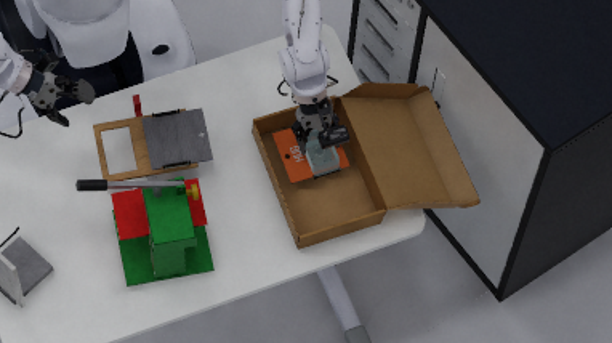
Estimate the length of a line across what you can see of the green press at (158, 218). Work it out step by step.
True size ≈ 40.5 cm
Edges: (109, 121), (188, 275)
Size in the image = √((188 − 109)² + (275 − 121)²) = 173 px
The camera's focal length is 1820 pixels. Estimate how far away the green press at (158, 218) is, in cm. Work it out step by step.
Depth = focal length × true size ÷ size in the image = 1820 × 40.5 ÷ 173 = 426.1 cm
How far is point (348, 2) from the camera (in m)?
5.20
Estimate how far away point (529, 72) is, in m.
4.09
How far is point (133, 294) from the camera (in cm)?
407.6
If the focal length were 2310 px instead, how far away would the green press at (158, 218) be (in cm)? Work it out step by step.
Depth = focal length × true size ÷ size in the image = 2310 × 40.5 ÷ 173 = 540.8 cm
